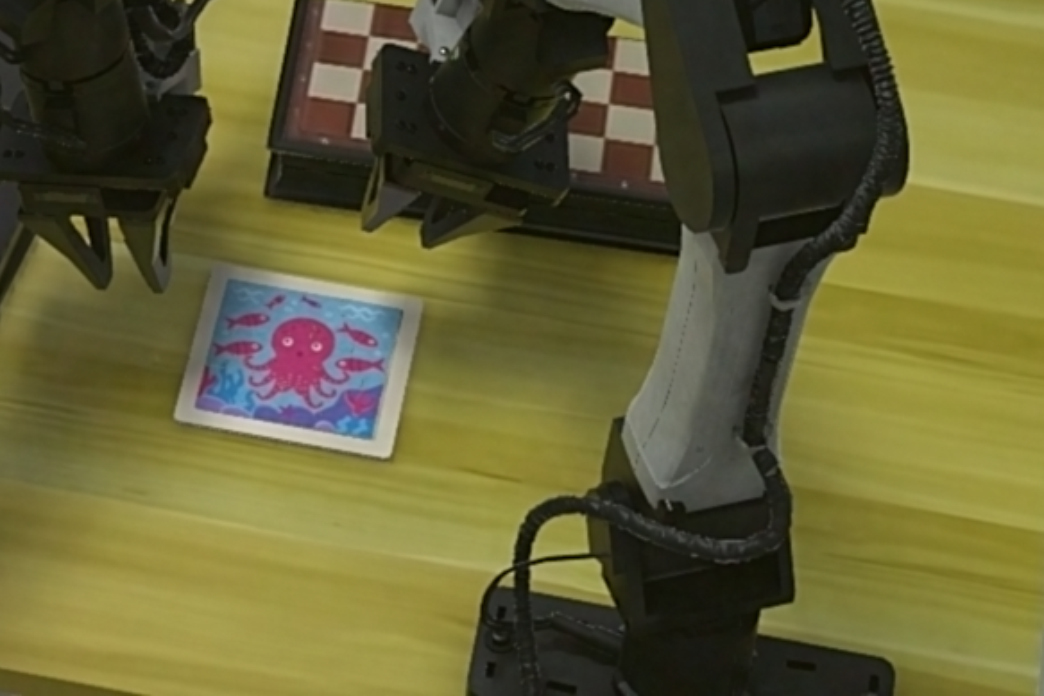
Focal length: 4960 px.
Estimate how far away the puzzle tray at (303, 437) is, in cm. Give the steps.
True span ≈ 11.0 cm
Opposite edges: (193, 342), (406, 381)
Apparent span = √((406 - 193)² + (381 - 342)²) = 217 px
Distance from the camera = focal length · true span / apparent span = 4960 · 11.0 / 217 = 251.4 cm
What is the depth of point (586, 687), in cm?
235.7
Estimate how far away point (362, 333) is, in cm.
255.1
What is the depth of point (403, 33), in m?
2.67
